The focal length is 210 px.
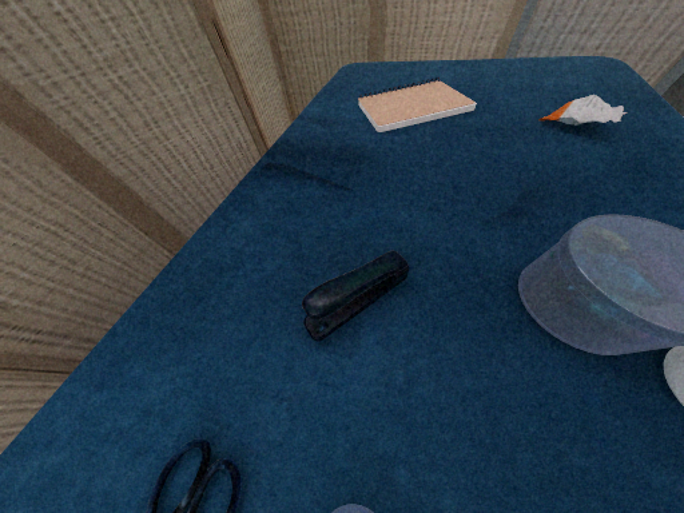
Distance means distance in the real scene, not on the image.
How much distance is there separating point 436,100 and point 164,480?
0.66 meters

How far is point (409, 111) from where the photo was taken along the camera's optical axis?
1.395ft

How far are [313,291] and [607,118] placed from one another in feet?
1.68

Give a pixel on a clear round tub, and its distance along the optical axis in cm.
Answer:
(555,286), 17.1 cm

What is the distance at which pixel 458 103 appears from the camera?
0.42 meters

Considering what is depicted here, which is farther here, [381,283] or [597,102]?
[597,102]

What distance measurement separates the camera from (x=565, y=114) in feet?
1.14

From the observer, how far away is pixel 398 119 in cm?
41.1

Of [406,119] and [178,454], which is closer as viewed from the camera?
[178,454]

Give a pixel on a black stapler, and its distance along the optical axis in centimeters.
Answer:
(356,283), 18.7 centimeters

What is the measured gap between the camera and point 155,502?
0.497 ft

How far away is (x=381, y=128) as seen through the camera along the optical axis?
0.41 metres

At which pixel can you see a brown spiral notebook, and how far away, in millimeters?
(428, 103), 436 millimeters

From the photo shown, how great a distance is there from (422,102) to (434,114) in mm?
56

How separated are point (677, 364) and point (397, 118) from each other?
46.3 centimetres

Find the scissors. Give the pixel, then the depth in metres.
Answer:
[197, 444], 0.165 metres

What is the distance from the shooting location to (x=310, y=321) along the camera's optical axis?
0.21 m

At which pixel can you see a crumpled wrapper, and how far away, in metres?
(580, 108), 0.337 metres

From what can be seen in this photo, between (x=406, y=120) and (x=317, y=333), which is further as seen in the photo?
(x=406, y=120)

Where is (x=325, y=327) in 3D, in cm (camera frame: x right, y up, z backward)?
(-1.6, -7.0, -20.6)

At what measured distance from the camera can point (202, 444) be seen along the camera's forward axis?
165 millimetres

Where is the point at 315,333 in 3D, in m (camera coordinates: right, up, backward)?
(-0.026, -0.075, -0.204)
